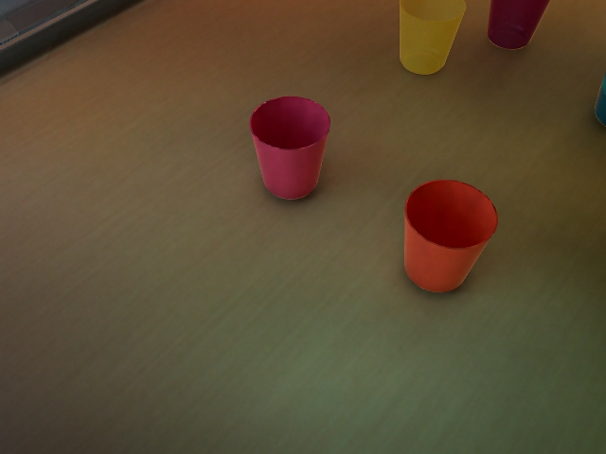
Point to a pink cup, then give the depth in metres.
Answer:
(295, 133), 0.640 metres

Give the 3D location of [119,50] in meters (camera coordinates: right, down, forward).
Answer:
(-0.237, -0.228, 0.797)

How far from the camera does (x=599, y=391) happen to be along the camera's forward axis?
50.4 centimetres

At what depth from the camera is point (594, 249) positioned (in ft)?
1.956

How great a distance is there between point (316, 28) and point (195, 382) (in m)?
0.522

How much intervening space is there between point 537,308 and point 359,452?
0.211 meters

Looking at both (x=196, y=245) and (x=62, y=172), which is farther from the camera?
(x=62, y=172)

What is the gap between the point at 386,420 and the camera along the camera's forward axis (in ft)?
1.598

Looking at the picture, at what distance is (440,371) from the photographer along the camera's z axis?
514 mm

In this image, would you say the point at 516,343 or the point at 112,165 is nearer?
the point at 516,343

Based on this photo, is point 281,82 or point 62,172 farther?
point 281,82

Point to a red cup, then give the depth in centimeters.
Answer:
(448, 245), 58.9 centimeters

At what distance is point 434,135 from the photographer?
697 millimetres

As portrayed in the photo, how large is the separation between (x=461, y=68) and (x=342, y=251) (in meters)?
0.331

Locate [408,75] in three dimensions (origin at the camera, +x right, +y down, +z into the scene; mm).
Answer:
(131, -189, 767)

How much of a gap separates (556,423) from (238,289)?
0.287 metres

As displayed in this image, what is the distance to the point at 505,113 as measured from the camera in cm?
72.2

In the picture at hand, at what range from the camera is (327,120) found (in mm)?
599

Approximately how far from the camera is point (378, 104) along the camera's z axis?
0.731 m
